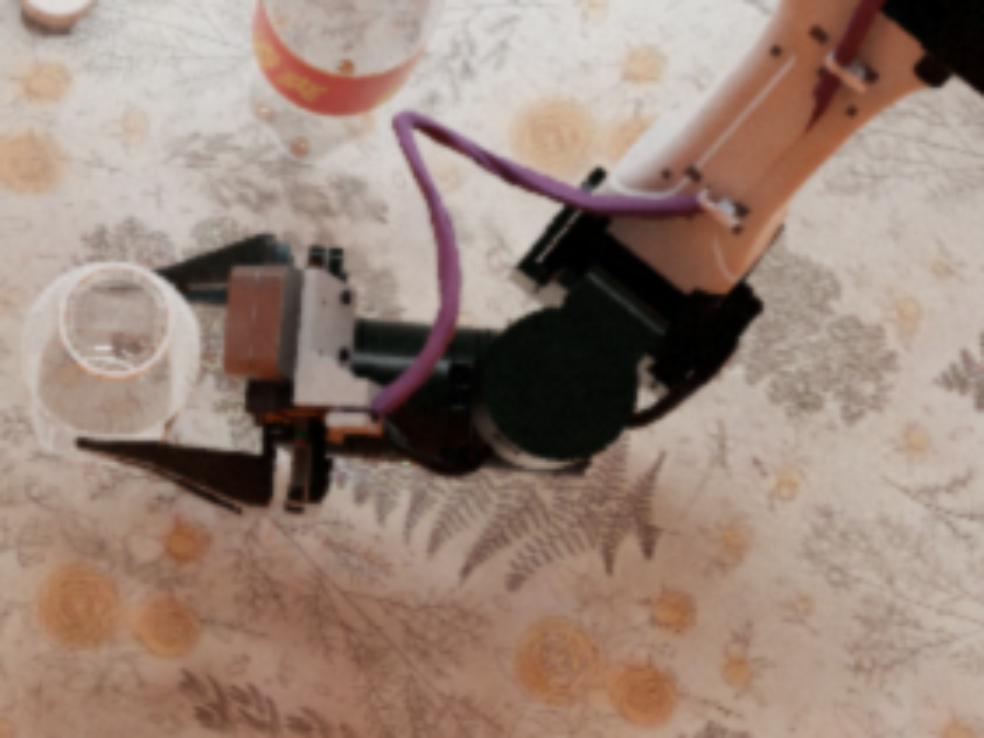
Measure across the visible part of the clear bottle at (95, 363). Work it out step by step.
Physical span: about 6.8 cm
Opposite edges: (21, 363), (198, 363)
Span in the image = 198 - 21 = 177 px
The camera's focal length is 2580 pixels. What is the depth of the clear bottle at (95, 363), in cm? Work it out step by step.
Depth = focal length * physical span / span in the image = 2580 * 6.8 / 177 = 99.1 cm
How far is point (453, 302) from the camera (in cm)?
92.2
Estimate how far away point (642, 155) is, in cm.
97.2
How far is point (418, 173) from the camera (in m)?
0.933
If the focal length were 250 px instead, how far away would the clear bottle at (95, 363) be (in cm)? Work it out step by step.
Depth = focal length * physical span / span in the image = 250 * 6.8 / 177 = 9.6 cm
